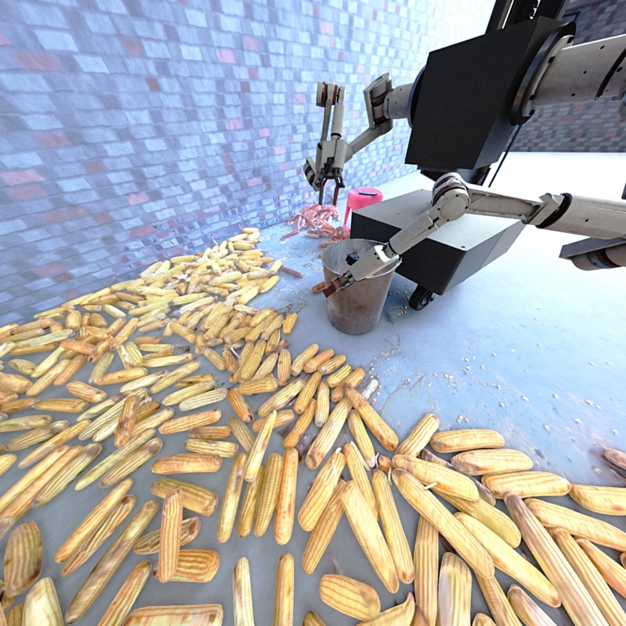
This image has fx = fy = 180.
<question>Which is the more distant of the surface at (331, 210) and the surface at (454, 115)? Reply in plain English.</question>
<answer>The surface at (331, 210) is farther.</answer>
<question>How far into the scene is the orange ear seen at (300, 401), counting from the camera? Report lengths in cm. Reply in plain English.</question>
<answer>The camera is 65.4 cm from the orange ear seen at (300, 401).</answer>
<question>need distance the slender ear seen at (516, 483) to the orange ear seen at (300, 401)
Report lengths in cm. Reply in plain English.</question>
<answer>Looks like 61.0 cm.</answer>
